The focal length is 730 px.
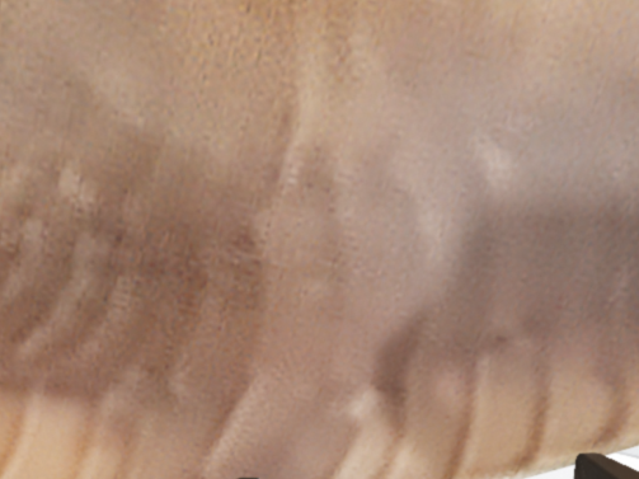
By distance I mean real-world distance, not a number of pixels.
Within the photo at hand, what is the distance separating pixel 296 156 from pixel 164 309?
3.5cm

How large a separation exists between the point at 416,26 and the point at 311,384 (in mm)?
63

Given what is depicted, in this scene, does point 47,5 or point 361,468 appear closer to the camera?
point 47,5

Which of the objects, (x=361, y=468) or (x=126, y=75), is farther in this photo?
(x=361, y=468)

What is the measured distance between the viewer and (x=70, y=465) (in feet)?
0.448

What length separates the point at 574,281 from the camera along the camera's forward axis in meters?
0.121

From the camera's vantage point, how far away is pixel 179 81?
11.3cm

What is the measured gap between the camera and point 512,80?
0.363 ft

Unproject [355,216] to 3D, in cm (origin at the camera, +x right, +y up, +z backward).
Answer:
(0.6, 0.4, -11.9)

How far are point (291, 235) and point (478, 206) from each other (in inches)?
1.21

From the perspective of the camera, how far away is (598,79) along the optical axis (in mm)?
110

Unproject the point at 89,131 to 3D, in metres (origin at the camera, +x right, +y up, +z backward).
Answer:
(-0.036, 0.017, -0.116)

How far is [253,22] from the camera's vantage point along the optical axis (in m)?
0.109

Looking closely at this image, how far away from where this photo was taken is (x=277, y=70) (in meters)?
0.112

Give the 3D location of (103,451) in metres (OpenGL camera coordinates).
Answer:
(-0.039, -0.039, -0.135)

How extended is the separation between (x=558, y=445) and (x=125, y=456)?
79mm

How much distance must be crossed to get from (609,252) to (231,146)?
0.064 metres

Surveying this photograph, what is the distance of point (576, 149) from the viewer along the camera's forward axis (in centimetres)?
11.4

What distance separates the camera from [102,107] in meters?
0.115
